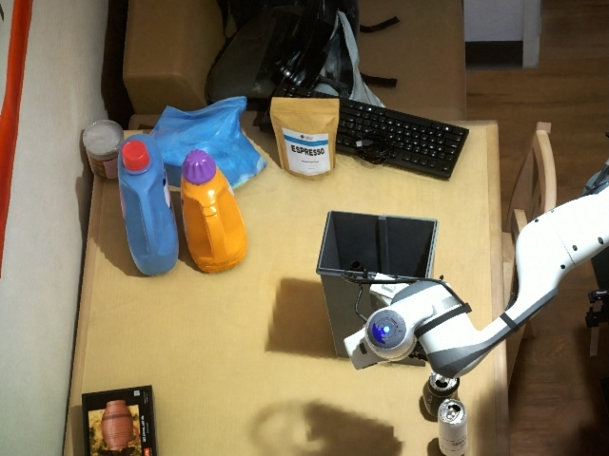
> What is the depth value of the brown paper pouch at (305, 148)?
4.61 m from the camera.
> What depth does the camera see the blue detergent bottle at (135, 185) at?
Roughly 4.41 m.
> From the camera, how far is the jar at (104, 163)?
Estimated at 4.67 m.
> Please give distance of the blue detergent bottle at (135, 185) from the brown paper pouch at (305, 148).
Somewhere around 0.42 m.
